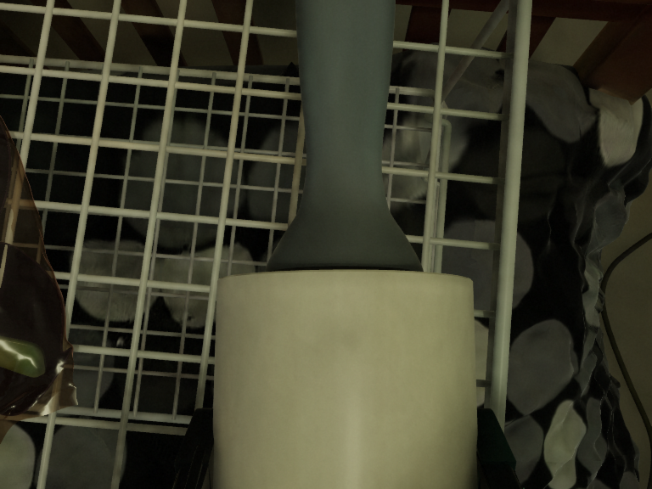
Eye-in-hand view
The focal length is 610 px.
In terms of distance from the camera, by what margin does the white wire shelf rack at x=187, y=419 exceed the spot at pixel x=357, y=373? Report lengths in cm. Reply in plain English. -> Behind the spot at pixel x=357, y=373, at a greater camera distance, sits the white wire shelf rack at x=187, y=419, by 29.7 cm.
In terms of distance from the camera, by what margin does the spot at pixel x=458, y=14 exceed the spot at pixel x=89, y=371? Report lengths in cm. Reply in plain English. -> Behind the spot at pixel x=89, y=371, at a greater camera distance, sits the spot at pixel x=458, y=14, by 95.6 cm.
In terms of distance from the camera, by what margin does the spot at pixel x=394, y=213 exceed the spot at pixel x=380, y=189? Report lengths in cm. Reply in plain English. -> Behind the spot at pixel x=380, y=189, at a greater camera distance, sits the spot at pixel x=394, y=213, by 44.8 cm.
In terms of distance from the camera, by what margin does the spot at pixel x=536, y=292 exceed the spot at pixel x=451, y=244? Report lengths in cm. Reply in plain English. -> Behind the spot at pixel x=451, y=244, at a greater camera distance, sits the spot at pixel x=536, y=292, by 34.7 cm.
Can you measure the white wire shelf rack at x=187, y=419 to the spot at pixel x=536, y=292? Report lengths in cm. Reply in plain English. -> The white wire shelf rack at x=187, y=419 and the spot at pixel x=536, y=292 sit about 35.3 cm from each other.
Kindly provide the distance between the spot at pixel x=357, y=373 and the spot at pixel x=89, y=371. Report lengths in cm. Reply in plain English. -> The direct distance between the spot at pixel x=357, y=373 and the spot at pixel x=89, y=371 works out to 51.2 cm.
